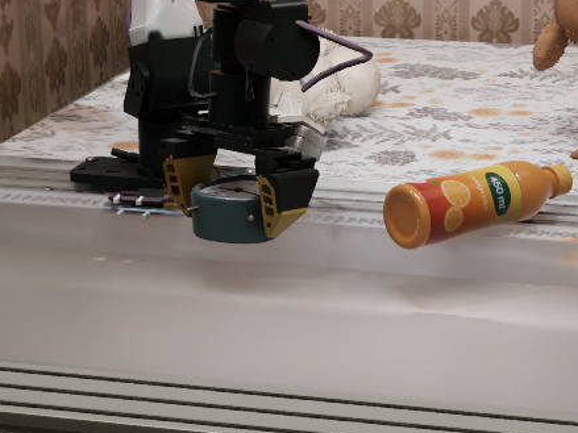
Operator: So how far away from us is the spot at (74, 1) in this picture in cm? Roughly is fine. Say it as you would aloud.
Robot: two hundred thirty-eight centimetres
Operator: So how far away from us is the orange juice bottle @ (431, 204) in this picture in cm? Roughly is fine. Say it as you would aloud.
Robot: one hundred sixty centimetres
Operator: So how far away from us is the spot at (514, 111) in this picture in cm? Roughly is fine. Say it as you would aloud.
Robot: two hundred eleven centimetres
